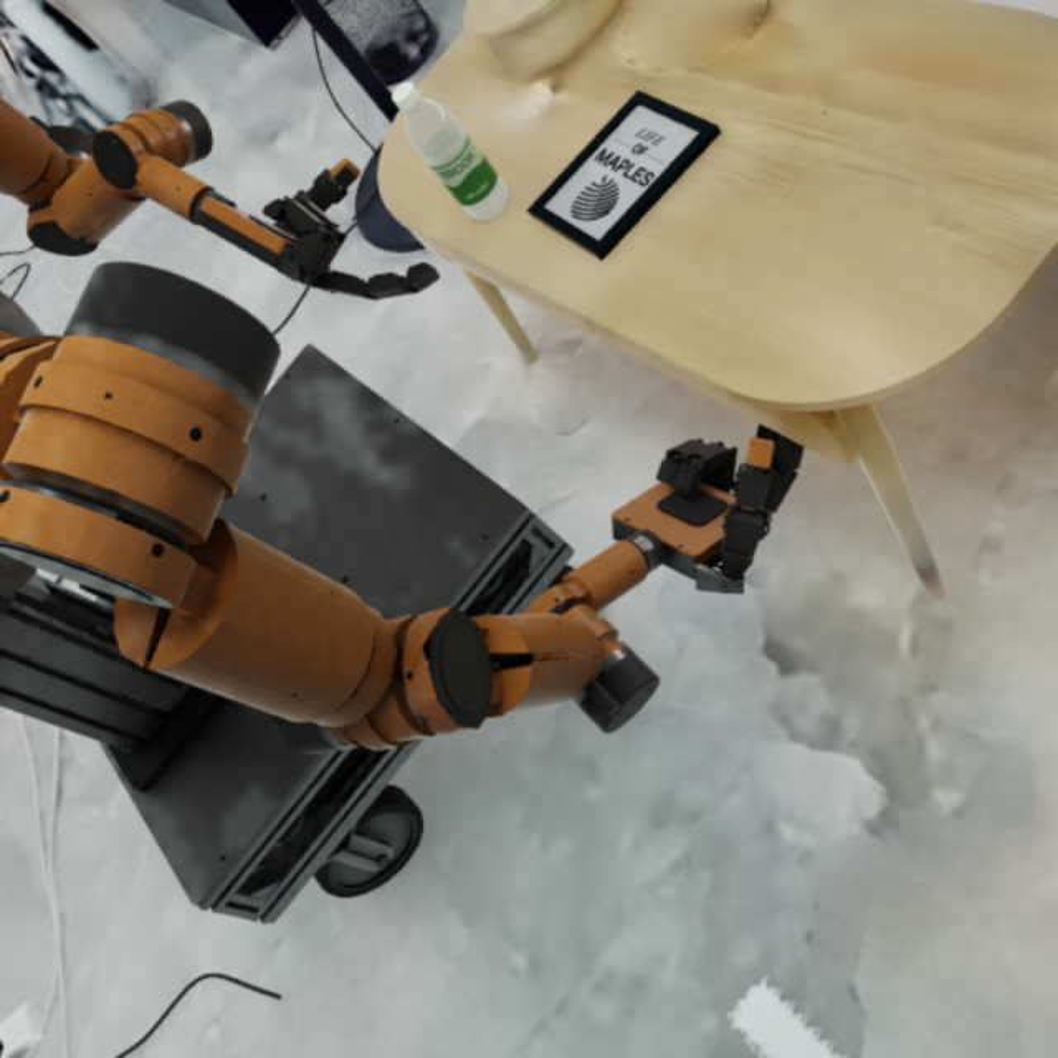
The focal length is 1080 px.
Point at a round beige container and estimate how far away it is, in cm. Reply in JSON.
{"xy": [582, 22], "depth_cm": 144.6}
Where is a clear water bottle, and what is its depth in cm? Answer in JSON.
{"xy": [480, 184], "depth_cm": 136.2}
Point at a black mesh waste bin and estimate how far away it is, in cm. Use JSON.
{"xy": [404, 55], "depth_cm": 251.1}
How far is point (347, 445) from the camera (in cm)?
145.7
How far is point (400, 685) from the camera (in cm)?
83.5
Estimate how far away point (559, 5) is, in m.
1.42
